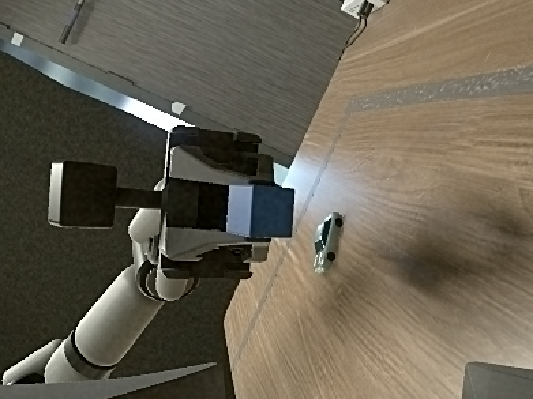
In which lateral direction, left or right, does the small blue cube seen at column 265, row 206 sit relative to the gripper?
Left.
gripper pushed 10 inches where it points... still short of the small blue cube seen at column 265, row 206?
No.
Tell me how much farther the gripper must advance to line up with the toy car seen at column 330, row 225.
~436 millimetres.
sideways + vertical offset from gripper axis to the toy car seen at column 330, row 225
Left 4 millimetres / down 45 millimetres.
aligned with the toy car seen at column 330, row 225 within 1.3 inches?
No.
